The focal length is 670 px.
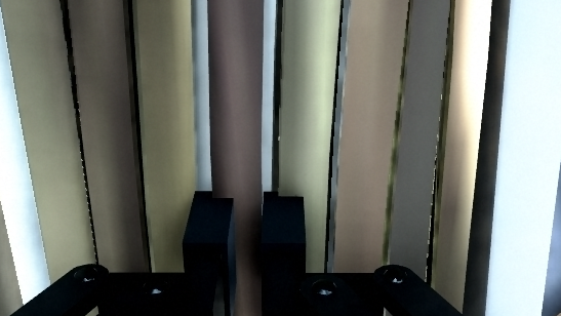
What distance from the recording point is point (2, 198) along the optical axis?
0.413ft

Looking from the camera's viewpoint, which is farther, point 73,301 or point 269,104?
point 269,104

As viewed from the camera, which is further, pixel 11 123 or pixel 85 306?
pixel 11 123

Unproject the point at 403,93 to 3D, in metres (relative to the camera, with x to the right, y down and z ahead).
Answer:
(0.020, -0.010, 0.107)

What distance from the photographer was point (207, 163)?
12.1 centimetres

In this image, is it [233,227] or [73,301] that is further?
[233,227]

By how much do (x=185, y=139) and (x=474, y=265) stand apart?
6.1cm

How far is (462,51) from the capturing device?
0.335ft

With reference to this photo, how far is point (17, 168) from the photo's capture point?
12.3 cm

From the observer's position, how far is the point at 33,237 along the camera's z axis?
0.129 metres

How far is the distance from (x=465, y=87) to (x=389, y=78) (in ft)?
0.039

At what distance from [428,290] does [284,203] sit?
3.1 cm

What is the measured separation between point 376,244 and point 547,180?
30mm

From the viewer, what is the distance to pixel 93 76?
4.23 inches

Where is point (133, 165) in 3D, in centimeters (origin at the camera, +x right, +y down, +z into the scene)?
(-2.5, 0.1, 11.4)

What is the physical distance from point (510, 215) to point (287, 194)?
1.51 inches

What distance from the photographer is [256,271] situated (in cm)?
12.2

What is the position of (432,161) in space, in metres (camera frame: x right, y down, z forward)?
(0.025, 0.001, 0.111)

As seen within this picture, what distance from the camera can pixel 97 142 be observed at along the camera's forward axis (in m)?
0.112

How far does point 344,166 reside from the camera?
0.363 feet

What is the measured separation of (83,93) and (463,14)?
0.060 meters
